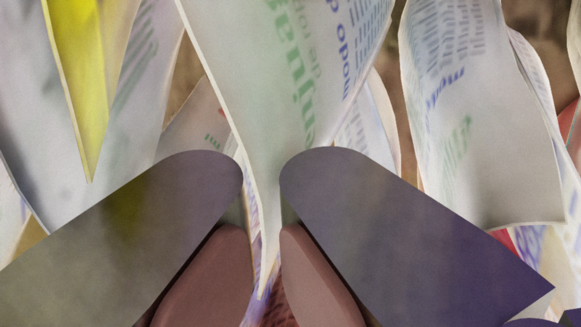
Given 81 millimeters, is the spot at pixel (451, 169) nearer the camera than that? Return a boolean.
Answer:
false
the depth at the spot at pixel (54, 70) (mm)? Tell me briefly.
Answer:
Roughly 142 millimeters from the viewpoint.
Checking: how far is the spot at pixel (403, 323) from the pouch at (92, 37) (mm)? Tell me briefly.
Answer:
Approximately 76 millimeters.
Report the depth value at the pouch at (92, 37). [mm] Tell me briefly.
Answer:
It's roughly 103 millimeters from the lens.
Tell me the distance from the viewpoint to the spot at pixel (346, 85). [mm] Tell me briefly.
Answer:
Looks like 167 millimeters.
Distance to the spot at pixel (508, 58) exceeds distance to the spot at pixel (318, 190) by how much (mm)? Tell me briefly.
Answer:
Something like 57 millimeters.
